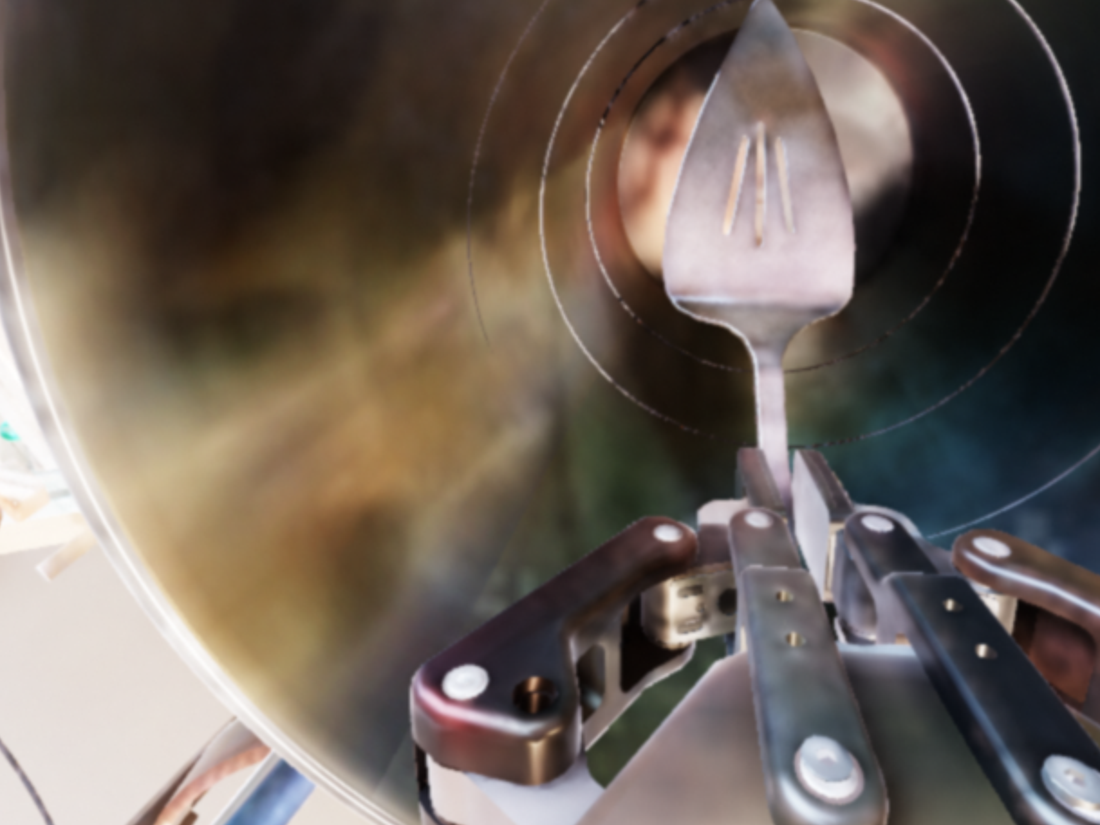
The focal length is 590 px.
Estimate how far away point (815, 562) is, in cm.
13.8
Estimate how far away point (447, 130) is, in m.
0.16
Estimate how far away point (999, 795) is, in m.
0.07
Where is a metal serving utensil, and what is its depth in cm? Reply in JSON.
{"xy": [770, 87], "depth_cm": 19.5}
